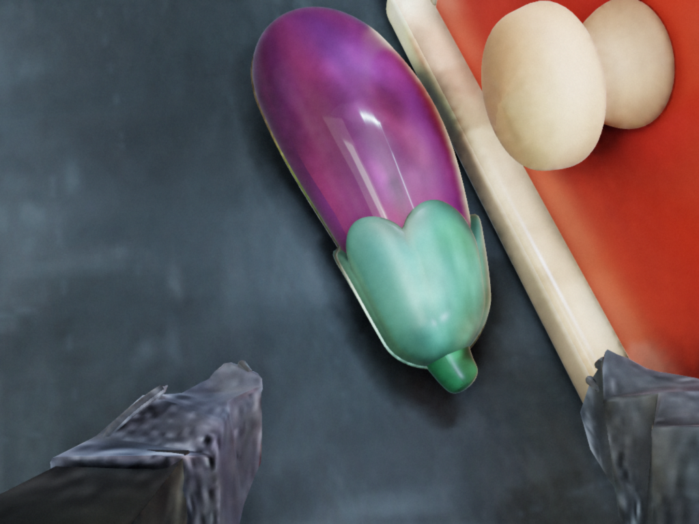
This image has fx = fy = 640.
(1) From the camera, how far is the surface at [585, 67] (centimetres)? Roughly is fine. Reply in plain English.
Solution: The z-distance from the camera to the surface at [585, 67] is 8cm.
(2) How far off is the surface at [543, 383] from whoever took this picture (centimetres)? Roughly is fine. Reply in plain English.
Solution: The distance between the lens and the surface at [543, 383] is 13cm.
(3) Give an estimate of the distance between the surface at [543, 383] and the purple eggplant near [310, 80]. Give it in centimetres. Roughly is fine. Reply in plain English.
Solution: The distance of the surface at [543, 383] from the purple eggplant near [310, 80] is about 8cm.
(4) From the camera, how far is the purple eggplant near [310, 80] (centimetres)? Roughly is fine. Reply in plain English.
Solution: The depth of the purple eggplant near [310, 80] is 12cm.
(5) hey which is further back, the surface at [136, 319] or the surface at [694, 97]
Reply in plain English.
Solution: As for the surface at [136, 319] and the surface at [694, 97], the farther away is the surface at [136, 319].
(6) What is the depth value of the surface at [377, 149] (centimetres)? Roughly is fine. Reply in plain English.
Solution: From where the picture was taken, the surface at [377, 149] is about 12cm away.
(7) whats closer to the camera the surface at [663, 507] or the surface at [122, 168]
Reply in plain English.
Solution: Of the two, the surface at [663, 507] and the surface at [122, 168], the one nearest the camera is the surface at [663, 507].
